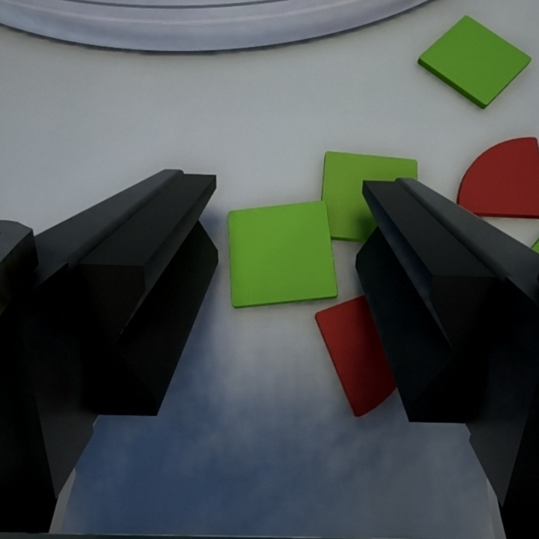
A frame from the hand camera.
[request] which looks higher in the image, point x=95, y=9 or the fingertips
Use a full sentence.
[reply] In the image, point x=95, y=9 appears higher than the fingertips.
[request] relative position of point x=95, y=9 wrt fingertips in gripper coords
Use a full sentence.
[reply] For the jaws to reach point x=95, y=9, they need to travel 55 millimeters left, 50 millimeters up and 41 millimeters forward.
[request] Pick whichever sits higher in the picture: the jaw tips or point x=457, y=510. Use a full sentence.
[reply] In the picture, the jaw tips appear higher than point x=457, y=510.
